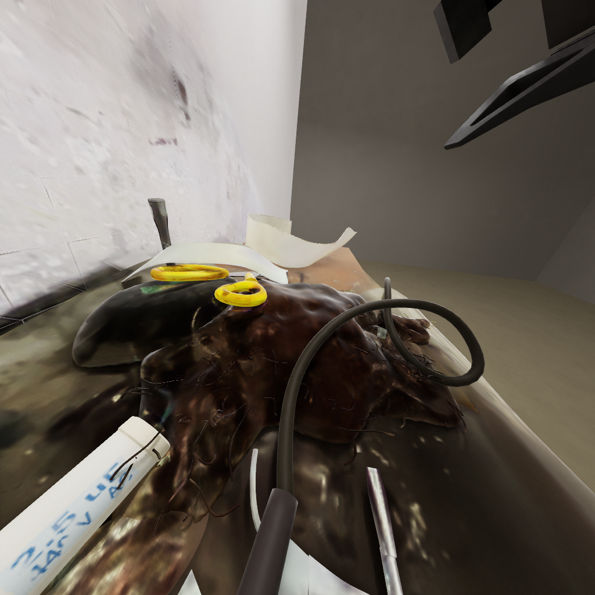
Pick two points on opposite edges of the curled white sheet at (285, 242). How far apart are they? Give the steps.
Physical span ≈ 22.3 cm
Endpoints: (245, 236), (335, 250)
Span in the image = √((335 − 245)² + (250 − 236)²) = 91 px
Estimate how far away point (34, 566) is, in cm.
6.9
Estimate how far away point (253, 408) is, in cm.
13.2
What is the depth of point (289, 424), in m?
0.11
